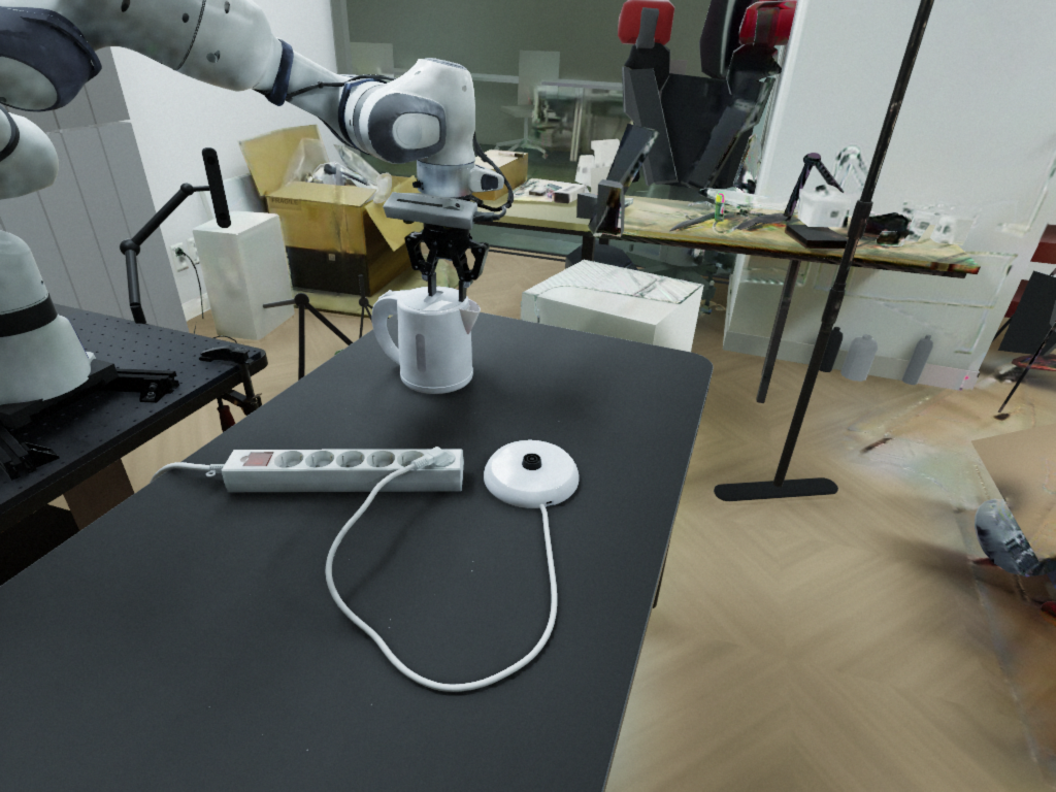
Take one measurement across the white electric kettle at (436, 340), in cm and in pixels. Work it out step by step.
Real size ~ 17.9 cm
Endpoints: (377, 340), (471, 340)
Size in pixels = 471 - 377 = 94 px
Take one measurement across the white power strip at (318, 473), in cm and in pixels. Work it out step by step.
Real size ~ 6.0 cm
Endpoints: (318, 449), (318, 491)
Size in pixels = 491 - 449 = 42 px
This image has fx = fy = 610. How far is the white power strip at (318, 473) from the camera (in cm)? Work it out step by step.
Depth = focal length * real size / size in pixels = 610 * 6.0 / 42 = 87.1 cm
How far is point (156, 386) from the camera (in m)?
1.038
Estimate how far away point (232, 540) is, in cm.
76.6
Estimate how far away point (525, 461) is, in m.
0.870
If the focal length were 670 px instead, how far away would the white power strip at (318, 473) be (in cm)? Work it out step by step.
Depth = focal length * real size / size in pixels = 670 * 6.0 / 42 = 95.7 cm
